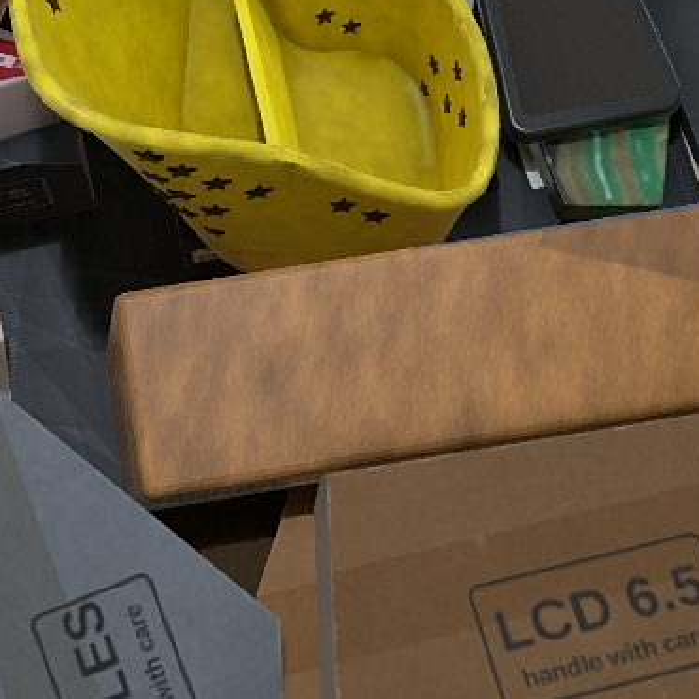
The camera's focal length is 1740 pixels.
- the spot at pixel (55,429) distance from viewpoint: 0.61 m
- the yellow container at (223,51) z distance from camera: 0.60 m
- viewer distance to the dark phone at (582,44): 0.62 m
- sensor-to-spot at pixel (647,293) distance: 0.50 m
